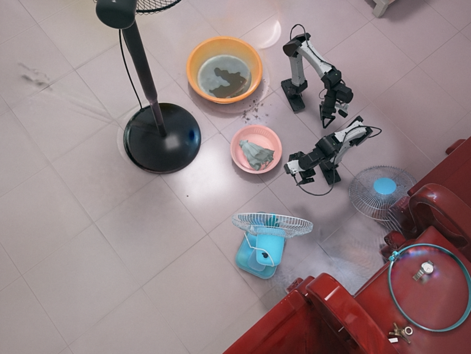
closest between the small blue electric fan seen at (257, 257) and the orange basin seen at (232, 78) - the small blue electric fan
